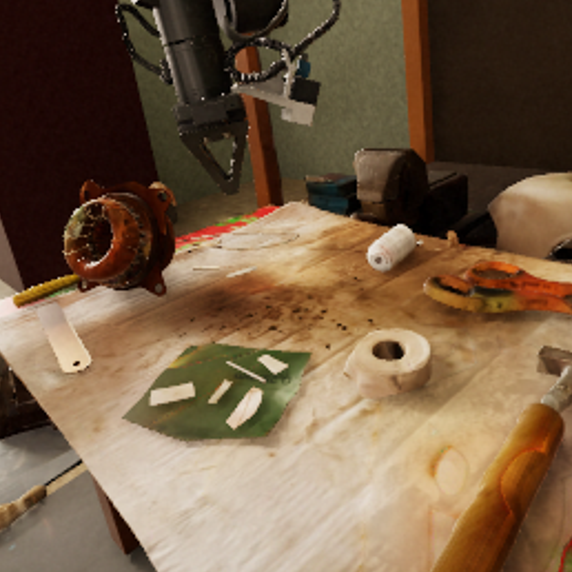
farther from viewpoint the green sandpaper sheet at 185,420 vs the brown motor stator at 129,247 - The brown motor stator
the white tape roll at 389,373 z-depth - 35.8 centimeters
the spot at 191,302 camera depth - 54.7 centimeters
